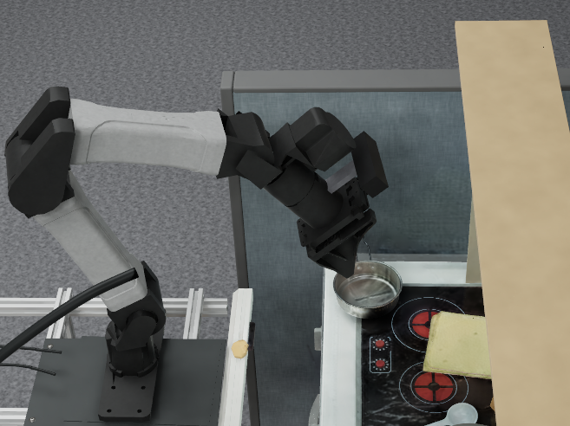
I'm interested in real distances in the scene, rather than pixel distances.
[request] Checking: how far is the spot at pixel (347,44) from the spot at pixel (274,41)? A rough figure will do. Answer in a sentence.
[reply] In the real scene, the spot at pixel (347,44) and the spot at pixel (274,41) are separated by 0.2 m, point to point.
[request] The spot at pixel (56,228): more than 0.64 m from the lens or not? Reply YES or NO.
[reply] YES
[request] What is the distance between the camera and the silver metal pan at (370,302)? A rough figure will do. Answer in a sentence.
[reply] The range from the camera to the silver metal pan at (370,302) is 1.8 m.
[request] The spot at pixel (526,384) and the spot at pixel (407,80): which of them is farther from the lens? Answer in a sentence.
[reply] Out of the spot at pixel (526,384) and the spot at pixel (407,80), the one further from the camera is the spot at pixel (407,80).
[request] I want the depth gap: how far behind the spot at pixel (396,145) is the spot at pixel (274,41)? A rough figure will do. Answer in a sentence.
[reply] The range offset of the spot at pixel (274,41) beyond the spot at pixel (396,145) is 1.6 m.
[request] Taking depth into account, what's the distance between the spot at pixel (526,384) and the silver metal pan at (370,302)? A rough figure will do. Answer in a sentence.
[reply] The straight-line distance between the spot at pixel (526,384) and the silver metal pan at (370,302) is 0.7 m.
